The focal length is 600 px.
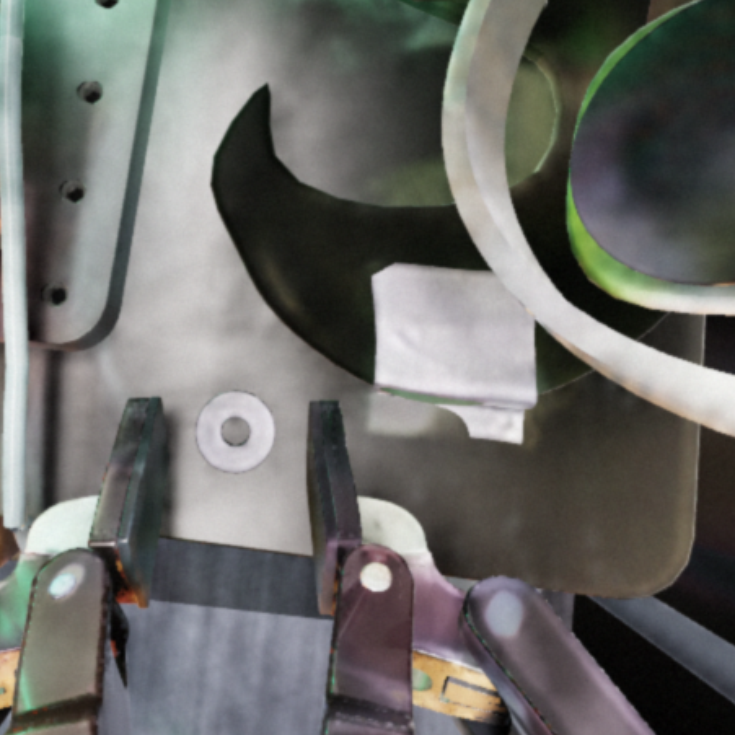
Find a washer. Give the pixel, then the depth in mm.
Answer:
(261, 434), 147 mm

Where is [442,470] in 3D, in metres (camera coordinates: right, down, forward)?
(0.015, 0.023, 0.159)

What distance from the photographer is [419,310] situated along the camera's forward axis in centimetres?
14.9

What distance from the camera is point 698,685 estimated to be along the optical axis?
0.806m

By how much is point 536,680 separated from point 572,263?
0.098 m

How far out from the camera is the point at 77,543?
103 mm

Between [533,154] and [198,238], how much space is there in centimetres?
9.2

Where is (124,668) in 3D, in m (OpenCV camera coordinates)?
(-0.044, 0.051, 0.106)

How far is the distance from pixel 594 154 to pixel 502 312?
55mm

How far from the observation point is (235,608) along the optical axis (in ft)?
3.217

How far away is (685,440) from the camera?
0.170m

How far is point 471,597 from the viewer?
101 mm

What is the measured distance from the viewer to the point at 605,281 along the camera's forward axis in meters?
0.106

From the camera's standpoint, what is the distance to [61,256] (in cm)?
12.9
